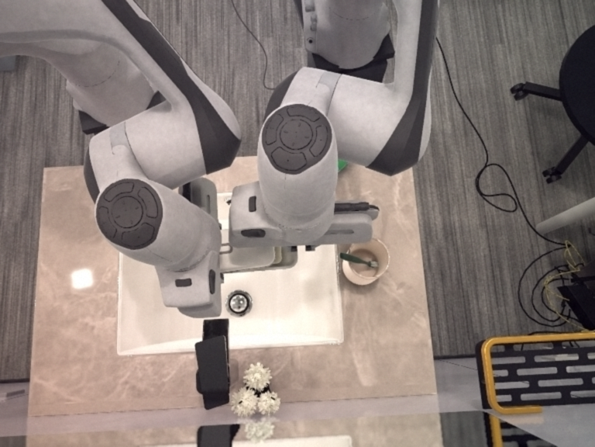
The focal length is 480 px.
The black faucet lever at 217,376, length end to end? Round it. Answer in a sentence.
I'd put the black faucet lever at 217,376 at 10 centimeters.
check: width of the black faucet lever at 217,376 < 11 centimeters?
yes
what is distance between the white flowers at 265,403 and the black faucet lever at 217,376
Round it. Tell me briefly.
Close to 9 centimeters.
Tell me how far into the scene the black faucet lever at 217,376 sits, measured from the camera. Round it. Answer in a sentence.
It's 76 centimeters away.
